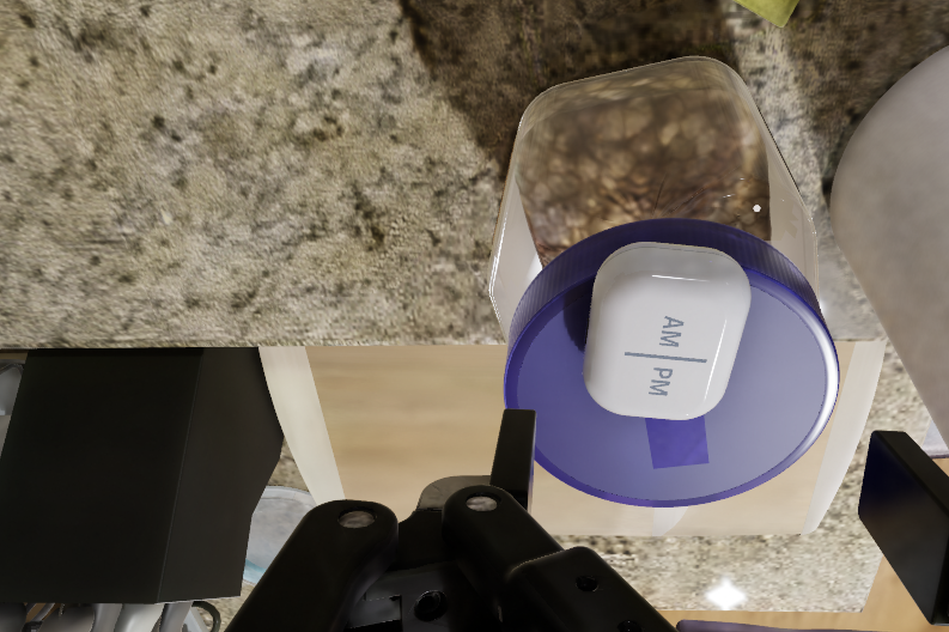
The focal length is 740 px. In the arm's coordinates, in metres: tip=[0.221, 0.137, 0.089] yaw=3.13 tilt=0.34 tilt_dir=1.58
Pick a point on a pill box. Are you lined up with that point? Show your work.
Pill box: pixel (665, 341)
Going straight down, the gripper lands at: (676, 326)
Offset right in the picture ≈ -0.002 m
Offset up in the picture ≈ -0.005 m
Picture right, in the arm's axes = (cos(yaw), sin(yaw)) = (cos(3.13), sin(3.13)) = (-1.000, 0.012)
Picture up, in the arm's axes = (-sin(yaw), cos(yaw)) = (-0.012, -1.000)
Move = offset right × picture right + offset up × picture up = -0.002 × (-1.000, 0.012) + (-0.005) × (-0.012, -1.000) = (0.002, 0.005) m
Target = tip + move = (0.221, 0.137) + (0.002, 0.005) = (0.223, 0.142) m
Distance to move = √(0.002² + 0.005²) = 0.005 m
Lined up (within 0.02 m)? 0.005 < 0.02, so yes
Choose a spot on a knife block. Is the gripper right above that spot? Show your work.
Knife block: pixel (171, 432)
Going straight down, the gripper lands at: (676, 326)
Offset right in the picture ≈ -0.291 m
Offset up in the picture ≈ -0.246 m
Picture right, in the arm's axes = (cos(yaw), sin(yaw)) = (cos(3.13), sin(3.13)) = (-1.000, 0.012)
Picture up, in the arm's axes = (-sin(yaw), cos(yaw)) = (-0.012, -1.000)
Move = offset right × picture right + offset up × picture up = -0.291 × (-1.000, 0.012) + (-0.246) × (-0.012, -1.000) = (0.294, 0.243) m
Target = tip + move = (0.221, 0.137) + (0.294, 0.243) = (0.515, 0.380) m
Distance to move = √(0.294² + 0.243²) = 0.381 m
Lined up (within 0.02 m)? 0.381 ≥ 0.02, so no
